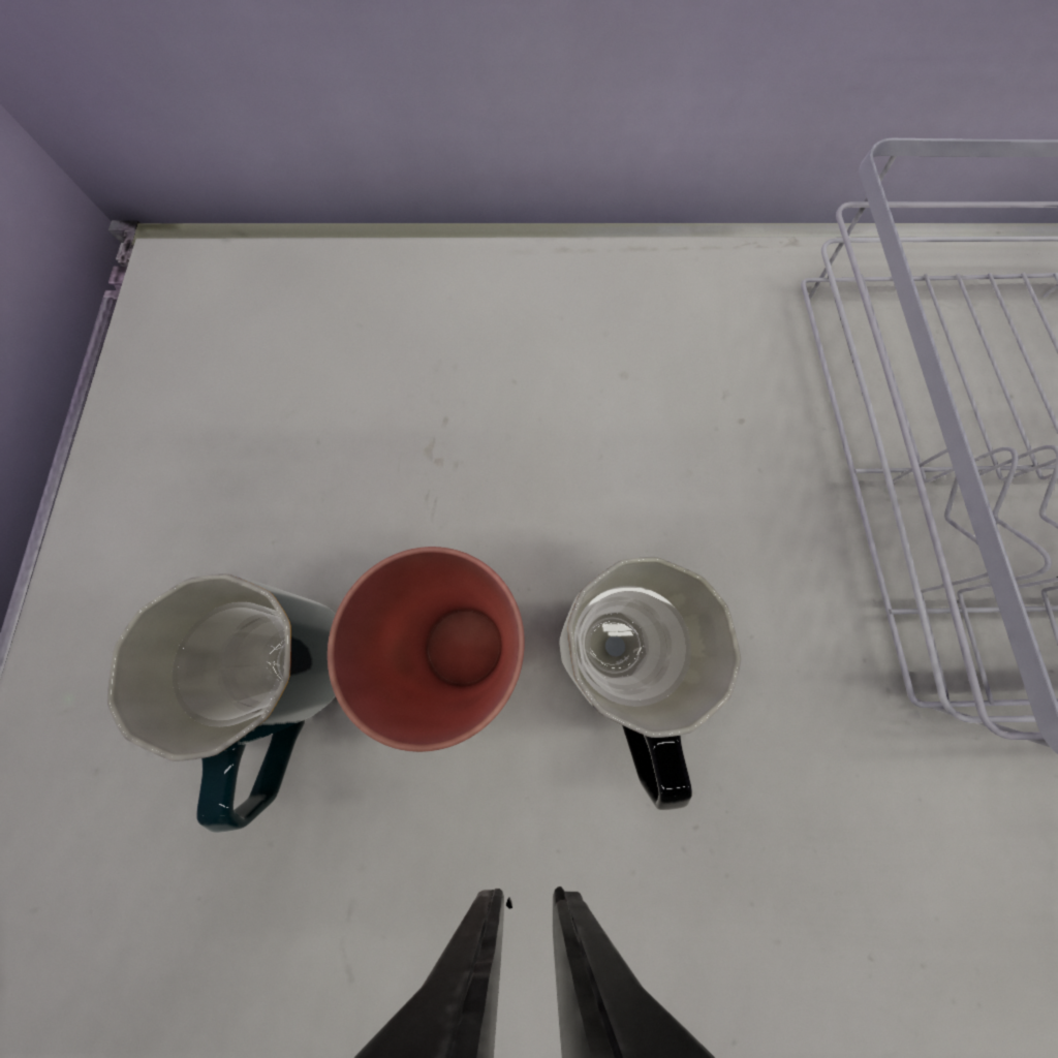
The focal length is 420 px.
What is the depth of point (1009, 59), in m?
0.329
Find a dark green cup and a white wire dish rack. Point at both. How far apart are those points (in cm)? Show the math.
Dark green cup: at (130, 685), depth ≈ 20.4 cm
White wire dish rack: at (904, 285), depth ≈ 26.7 cm
Offset across the image ≈ 48.7 cm
Depth offset = 26.7 - 20.4 = 6.3 cm
Distance = sqrt(offset across the image^2 + depth offset^2) = sqrt(48.7^2 + 6.3^2) = 49.1 cm
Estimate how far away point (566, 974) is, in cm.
6.7
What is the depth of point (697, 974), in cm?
26.0
